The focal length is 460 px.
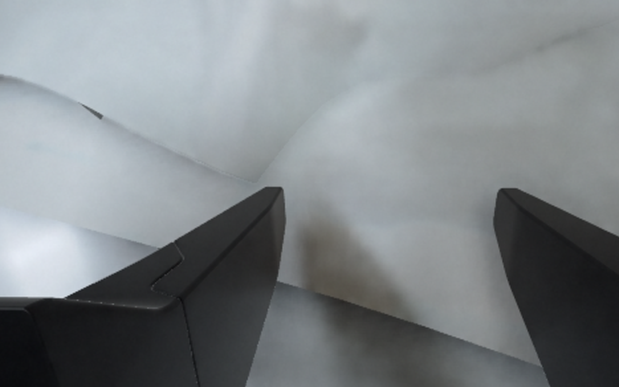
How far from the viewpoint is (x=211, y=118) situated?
125mm

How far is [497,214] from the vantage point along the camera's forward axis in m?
0.10

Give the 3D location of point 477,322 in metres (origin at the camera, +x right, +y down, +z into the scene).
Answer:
(0.041, 0.031, 0.110)

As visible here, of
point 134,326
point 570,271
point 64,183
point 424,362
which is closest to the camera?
point 134,326

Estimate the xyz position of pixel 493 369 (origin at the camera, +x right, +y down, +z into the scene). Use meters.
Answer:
(0.045, 0.042, 0.111)

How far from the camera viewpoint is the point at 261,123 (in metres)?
0.13

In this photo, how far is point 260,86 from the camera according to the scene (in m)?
0.13

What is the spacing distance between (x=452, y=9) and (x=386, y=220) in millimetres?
65

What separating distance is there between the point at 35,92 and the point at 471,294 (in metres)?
0.14

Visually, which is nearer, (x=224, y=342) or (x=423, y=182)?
(x=224, y=342)

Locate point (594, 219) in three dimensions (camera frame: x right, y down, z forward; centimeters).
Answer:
(7.4, 0.7, 11.4)

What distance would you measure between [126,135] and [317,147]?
5.6cm

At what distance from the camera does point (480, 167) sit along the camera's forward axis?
120 millimetres

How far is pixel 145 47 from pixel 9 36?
0.05m

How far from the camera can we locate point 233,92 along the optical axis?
127 millimetres

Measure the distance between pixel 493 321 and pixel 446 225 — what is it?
25 millimetres

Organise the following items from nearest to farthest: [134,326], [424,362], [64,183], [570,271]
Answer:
[134,326] → [570,271] → [424,362] → [64,183]

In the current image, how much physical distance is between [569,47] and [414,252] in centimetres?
7.7

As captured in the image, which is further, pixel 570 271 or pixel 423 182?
pixel 423 182

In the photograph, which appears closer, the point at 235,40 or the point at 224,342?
the point at 224,342

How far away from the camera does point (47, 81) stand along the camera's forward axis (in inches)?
5.27

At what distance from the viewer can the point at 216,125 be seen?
125 millimetres

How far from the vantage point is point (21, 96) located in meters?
0.15
